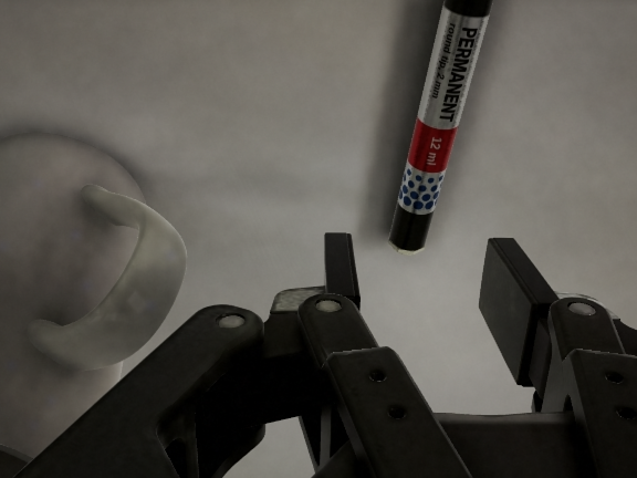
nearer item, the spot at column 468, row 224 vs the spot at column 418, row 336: The spot at column 468, row 224.
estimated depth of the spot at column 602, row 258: 29.1 cm.
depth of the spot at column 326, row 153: 25.2 cm.
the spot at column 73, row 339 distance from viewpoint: 16.3 cm.
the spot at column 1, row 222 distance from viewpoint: 19.9 cm.
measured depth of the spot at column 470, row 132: 24.7 cm.
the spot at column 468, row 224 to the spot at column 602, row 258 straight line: 6.8 cm.
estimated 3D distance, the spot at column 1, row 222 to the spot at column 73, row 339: 5.8 cm.
